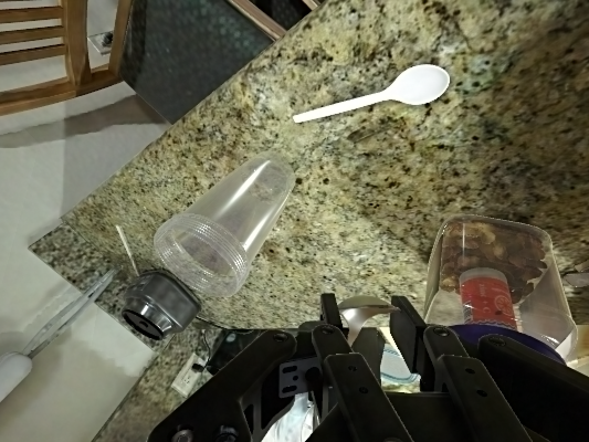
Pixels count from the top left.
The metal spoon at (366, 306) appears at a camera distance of 5 inches.
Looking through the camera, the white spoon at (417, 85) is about 12 inches away.
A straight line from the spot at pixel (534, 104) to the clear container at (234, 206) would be 12 inches long.
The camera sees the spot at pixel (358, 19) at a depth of 11 inches.
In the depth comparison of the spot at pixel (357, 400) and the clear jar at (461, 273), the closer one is the spot at pixel (357, 400).
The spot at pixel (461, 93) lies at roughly 11 inches from the camera.
